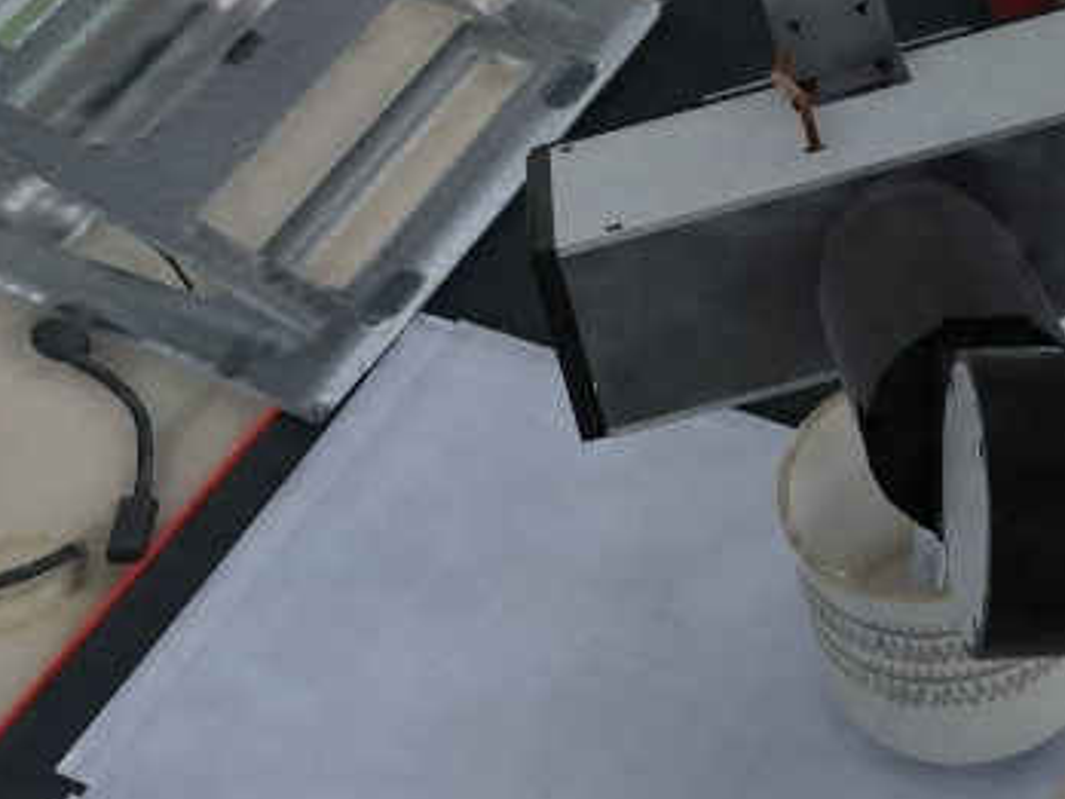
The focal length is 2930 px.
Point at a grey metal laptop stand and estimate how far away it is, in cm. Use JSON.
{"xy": [68, 176], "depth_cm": 107.1}
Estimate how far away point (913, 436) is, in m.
0.523
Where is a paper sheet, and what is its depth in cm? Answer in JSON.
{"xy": [292, 491], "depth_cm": 99.3}
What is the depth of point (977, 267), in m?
0.541
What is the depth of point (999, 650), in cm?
47.3
